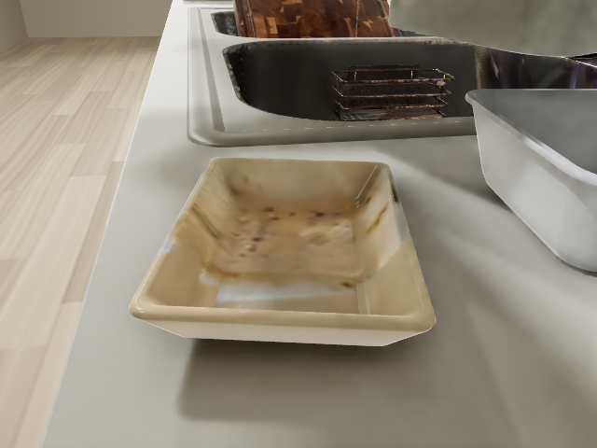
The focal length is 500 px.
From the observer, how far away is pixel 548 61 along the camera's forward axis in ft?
2.094

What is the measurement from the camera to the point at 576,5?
0.583 feet

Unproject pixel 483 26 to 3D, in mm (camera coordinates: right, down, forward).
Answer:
(74, -79, 199)

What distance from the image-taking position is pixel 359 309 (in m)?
0.162

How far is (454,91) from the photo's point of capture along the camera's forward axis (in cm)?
74.3

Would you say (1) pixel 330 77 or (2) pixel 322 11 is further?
(2) pixel 322 11

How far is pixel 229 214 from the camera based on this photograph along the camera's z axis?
21.1 cm

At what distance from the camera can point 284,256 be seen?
0.622 ft

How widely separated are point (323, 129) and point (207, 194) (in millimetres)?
145

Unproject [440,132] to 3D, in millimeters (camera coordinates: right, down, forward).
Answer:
(95, -61, 332)

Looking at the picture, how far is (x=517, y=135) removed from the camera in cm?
20.1

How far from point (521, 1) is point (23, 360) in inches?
60.24

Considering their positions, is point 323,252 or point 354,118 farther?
point 354,118

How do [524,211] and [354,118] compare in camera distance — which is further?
[354,118]

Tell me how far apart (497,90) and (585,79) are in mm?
405

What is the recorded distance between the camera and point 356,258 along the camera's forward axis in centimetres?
18.8

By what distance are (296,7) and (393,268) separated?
91.4 centimetres
